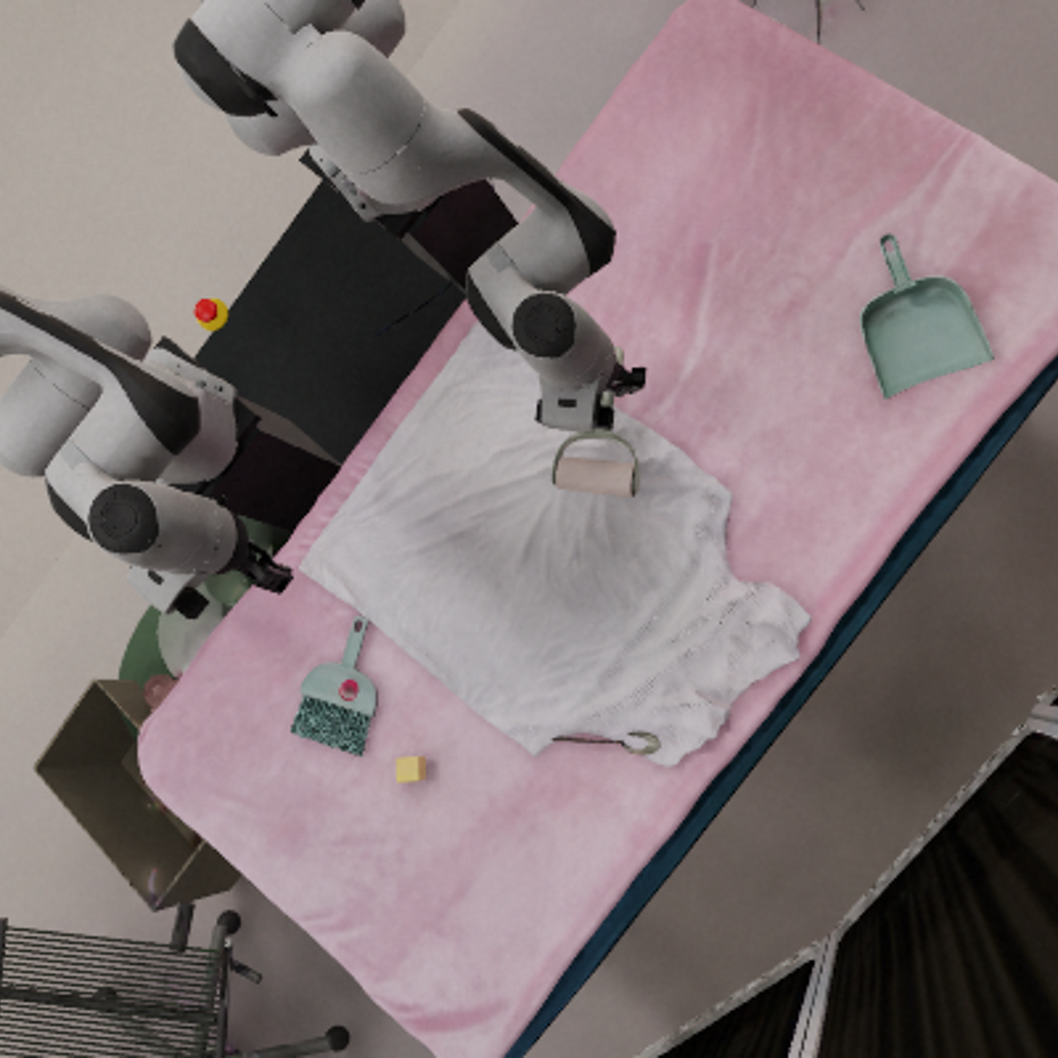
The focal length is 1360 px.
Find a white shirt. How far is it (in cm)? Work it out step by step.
Location: (432, 525)
Endpoints: (389, 439), (735, 698)
Span in the image = sqrt((735 - 389)^2 + (698 - 439)^2) = 432 px
Real span ≈ 60.1 cm
Depth = focal length * real span / span in the image = 1360 * 60.1 / 432 = 189.2 cm
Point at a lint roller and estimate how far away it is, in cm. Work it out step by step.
Location: (572, 472)
Endpoints: (555, 457), (640, 466)
Span in the image = sqrt((640 - 555)^2 + (466 - 457)^2) = 85 px
Real span ≈ 11.2 cm
Depth = focal length * real span / span in the image = 1360 * 11.2 / 85 = 179.2 cm
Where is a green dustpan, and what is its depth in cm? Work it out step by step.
Location: (911, 337)
Endpoints: (886, 232), (938, 377)
Span in the image = sqrt((938 - 886)^2 + (377 - 232)^2) = 154 px
Real span ≈ 19.8 cm
Depth = focal length * real span / span in the image = 1360 * 19.8 / 154 = 174.9 cm
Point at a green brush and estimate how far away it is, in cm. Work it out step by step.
Location: (334, 691)
Endpoints: (324, 745), (364, 616)
Span in the image = sqrt((364 - 324)^2 + (745 - 616)^2) = 135 px
Real span ≈ 18.8 cm
Depth = focal length * real span / span in the image = 1360 * 18.8 / 135 = 189.4 cm
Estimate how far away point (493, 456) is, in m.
1.894
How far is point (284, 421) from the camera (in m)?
2.296
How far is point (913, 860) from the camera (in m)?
2.180
